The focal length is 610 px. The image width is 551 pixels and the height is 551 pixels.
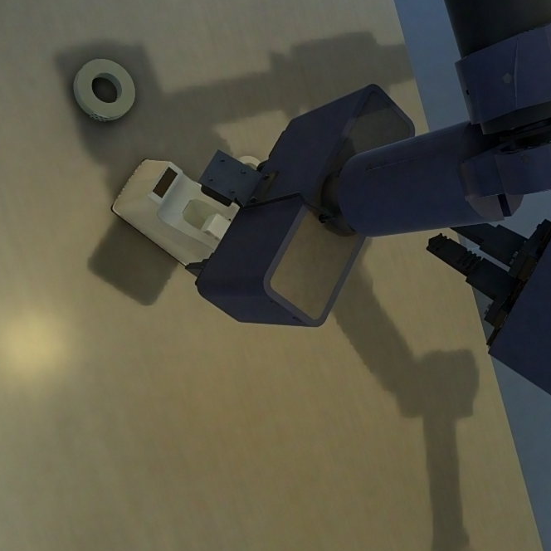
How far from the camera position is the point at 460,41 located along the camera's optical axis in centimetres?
22.8

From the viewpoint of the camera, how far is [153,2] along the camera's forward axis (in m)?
0.522

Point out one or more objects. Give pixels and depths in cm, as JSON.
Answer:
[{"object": "tape roll", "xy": [124, 94], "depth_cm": 49.2}]

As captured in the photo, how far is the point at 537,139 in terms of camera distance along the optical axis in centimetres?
22.5

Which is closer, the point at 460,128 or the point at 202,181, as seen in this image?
the point at 460,128

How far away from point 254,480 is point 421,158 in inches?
15.00

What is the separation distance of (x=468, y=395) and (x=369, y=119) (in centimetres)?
45.0

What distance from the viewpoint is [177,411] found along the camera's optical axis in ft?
1.706

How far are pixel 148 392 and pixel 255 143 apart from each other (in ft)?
0.805

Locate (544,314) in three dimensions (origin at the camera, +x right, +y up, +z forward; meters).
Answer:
(0.178, -0.026, 0.402)

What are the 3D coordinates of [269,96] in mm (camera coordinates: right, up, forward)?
(-6, 171, 580)

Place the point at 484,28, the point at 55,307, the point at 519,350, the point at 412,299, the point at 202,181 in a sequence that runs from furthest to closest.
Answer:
the point at 412,299
the point at 55,307
the point at 519,350
the point at 202,181
the point at 484,28

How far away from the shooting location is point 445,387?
2.263 ft

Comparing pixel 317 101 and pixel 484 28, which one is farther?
pixel 317 101

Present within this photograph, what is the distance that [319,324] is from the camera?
338mm

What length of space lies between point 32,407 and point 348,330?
30.3 centimetres

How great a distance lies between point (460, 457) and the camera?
69.9cm

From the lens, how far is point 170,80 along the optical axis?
527 millimetres
